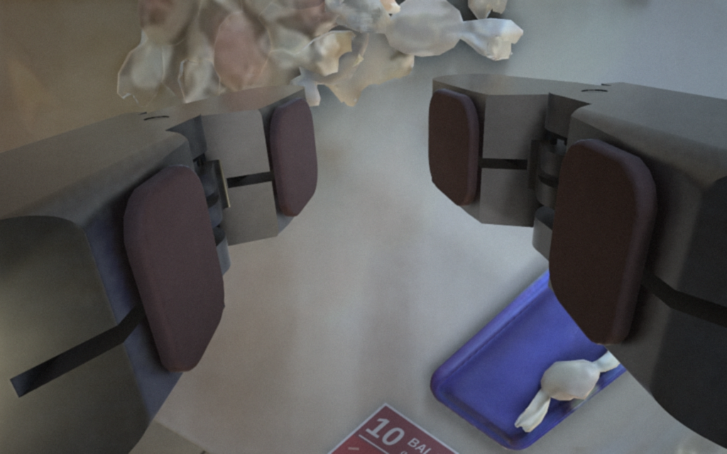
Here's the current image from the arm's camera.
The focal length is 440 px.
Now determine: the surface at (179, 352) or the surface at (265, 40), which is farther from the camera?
The surface at (265, 40).
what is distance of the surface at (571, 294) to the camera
About 0.075 m.
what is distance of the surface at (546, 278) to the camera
About 0.226 m.
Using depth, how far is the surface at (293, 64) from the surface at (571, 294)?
About 0.146 m.
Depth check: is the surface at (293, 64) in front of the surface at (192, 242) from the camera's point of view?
No.
